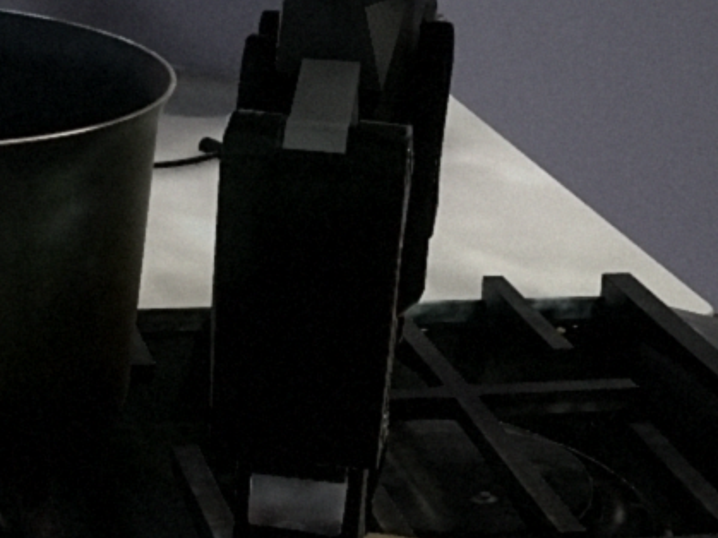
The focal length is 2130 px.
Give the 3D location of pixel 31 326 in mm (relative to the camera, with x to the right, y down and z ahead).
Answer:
(-106, 19, 690)

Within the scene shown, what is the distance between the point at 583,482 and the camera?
0.838 meters

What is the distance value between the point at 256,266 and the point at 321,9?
0.044 m

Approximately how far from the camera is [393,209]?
0.307m

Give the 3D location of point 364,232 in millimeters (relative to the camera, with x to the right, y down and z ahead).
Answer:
(1, -5, 310)

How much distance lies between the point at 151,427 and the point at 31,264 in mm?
233

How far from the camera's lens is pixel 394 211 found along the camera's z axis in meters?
0.307

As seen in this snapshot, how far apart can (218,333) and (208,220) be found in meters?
0.784

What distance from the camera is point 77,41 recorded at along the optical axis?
80.2 cm

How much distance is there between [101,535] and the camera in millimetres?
804

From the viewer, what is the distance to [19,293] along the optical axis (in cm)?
68.2

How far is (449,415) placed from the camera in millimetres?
828

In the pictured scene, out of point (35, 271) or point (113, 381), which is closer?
point (35, 271)

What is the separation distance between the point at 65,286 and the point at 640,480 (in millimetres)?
300

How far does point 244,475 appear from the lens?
1.192 feet
